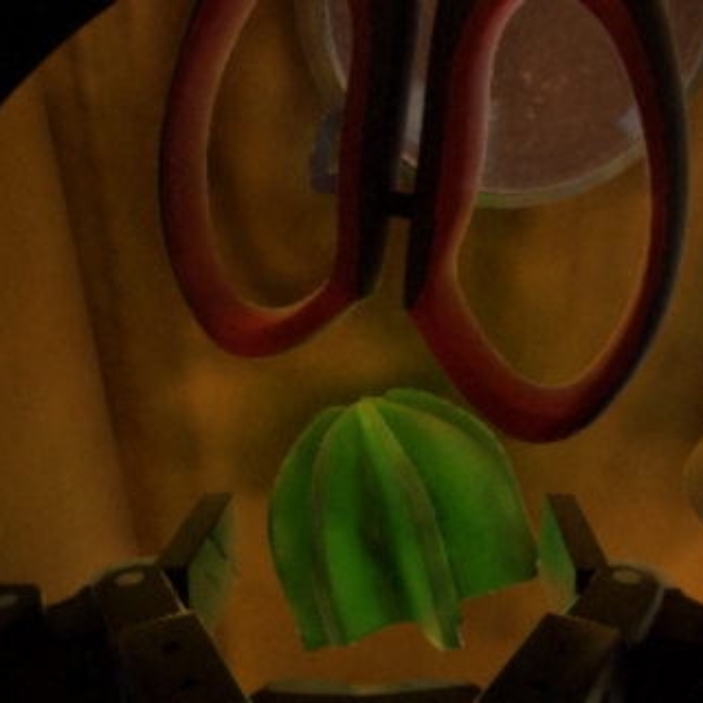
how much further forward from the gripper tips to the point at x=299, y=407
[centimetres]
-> 1.4 centimetres
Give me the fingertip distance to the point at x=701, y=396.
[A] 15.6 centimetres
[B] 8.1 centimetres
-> [B] 8.1 centimetres
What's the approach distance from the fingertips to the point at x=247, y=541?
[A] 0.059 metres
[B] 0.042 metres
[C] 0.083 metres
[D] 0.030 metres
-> [D] 0.030 metres
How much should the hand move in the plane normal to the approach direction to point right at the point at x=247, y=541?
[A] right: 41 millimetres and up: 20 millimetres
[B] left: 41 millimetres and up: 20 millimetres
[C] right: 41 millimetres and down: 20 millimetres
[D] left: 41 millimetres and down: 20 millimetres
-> [D] left: 41 millimetres and down: 20 millimetres
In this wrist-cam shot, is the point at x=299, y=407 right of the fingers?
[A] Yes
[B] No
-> [B] No
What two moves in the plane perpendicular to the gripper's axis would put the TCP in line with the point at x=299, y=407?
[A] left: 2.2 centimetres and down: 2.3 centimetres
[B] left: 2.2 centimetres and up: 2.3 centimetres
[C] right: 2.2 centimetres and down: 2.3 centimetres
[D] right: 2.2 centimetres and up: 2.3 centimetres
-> [B] left: 2.2 centimetres and up: 2.3 centimetres
